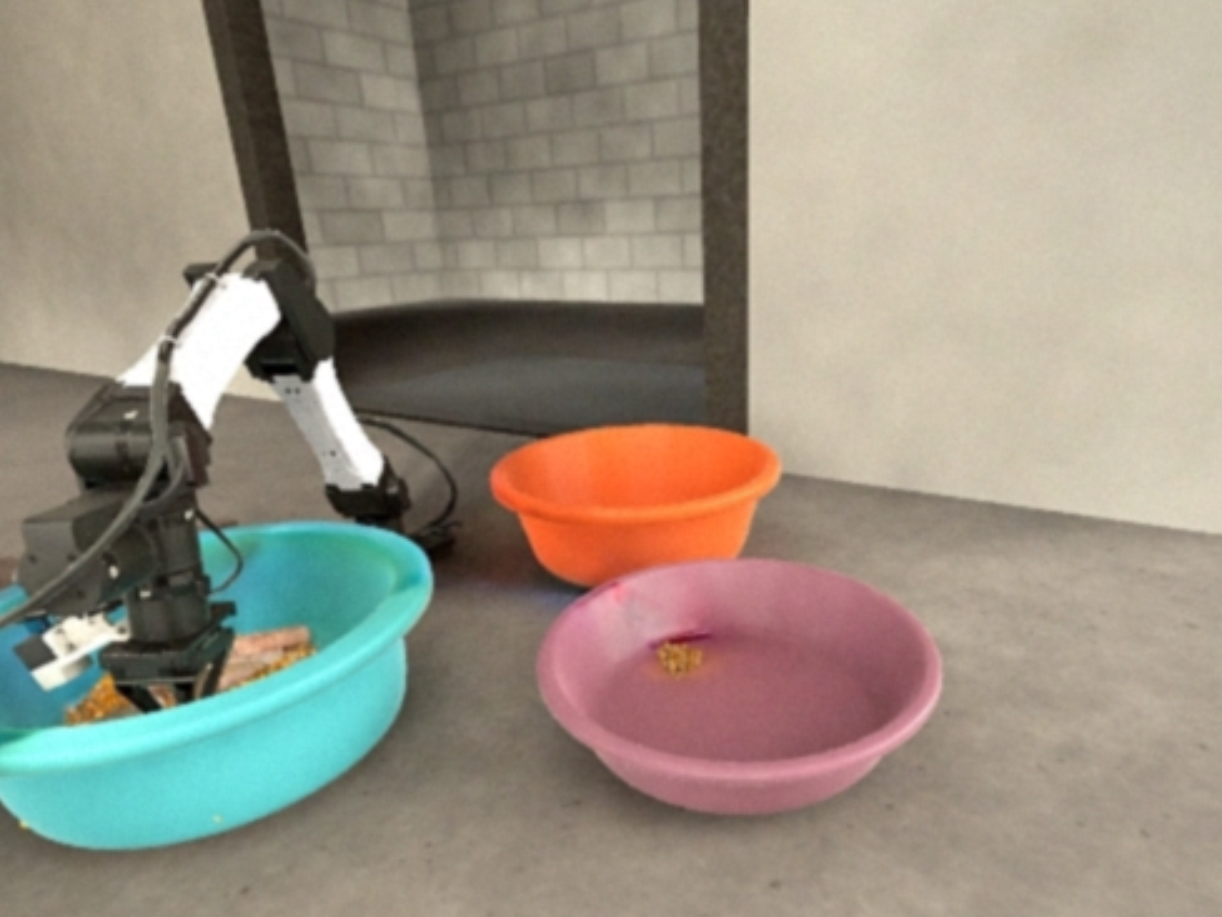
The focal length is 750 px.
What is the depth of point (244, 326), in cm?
69.8
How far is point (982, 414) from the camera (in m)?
1.207
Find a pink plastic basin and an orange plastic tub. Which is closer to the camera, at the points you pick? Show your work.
Pink plastic basin: pixel (792, 647), depth ≈ 83.4 cm
Orange plastic tub: pixel (704, 482), depth ≈ 121.7 cm
Comparison: 83.4 < 121.7
Closer to the camera: pink plastic basin
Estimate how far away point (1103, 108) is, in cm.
100.7
